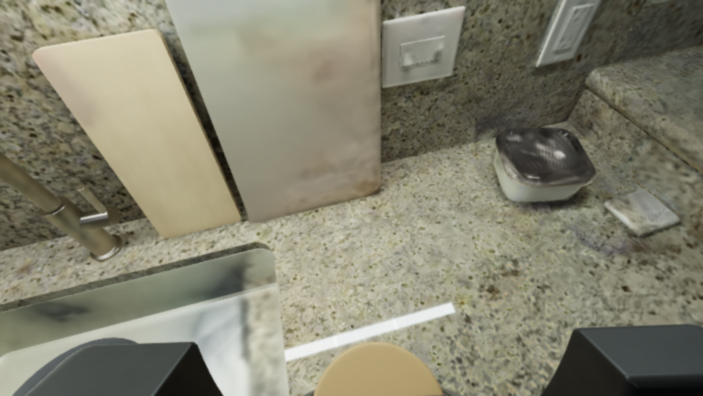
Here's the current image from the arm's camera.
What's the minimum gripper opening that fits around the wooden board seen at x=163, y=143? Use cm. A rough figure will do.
14 cm.
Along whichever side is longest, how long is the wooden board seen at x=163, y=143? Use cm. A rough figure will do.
30 cm.
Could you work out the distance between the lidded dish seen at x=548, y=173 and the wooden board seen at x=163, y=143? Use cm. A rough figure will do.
58 cm.
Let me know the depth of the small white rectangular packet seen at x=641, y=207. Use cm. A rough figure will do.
52 cm.
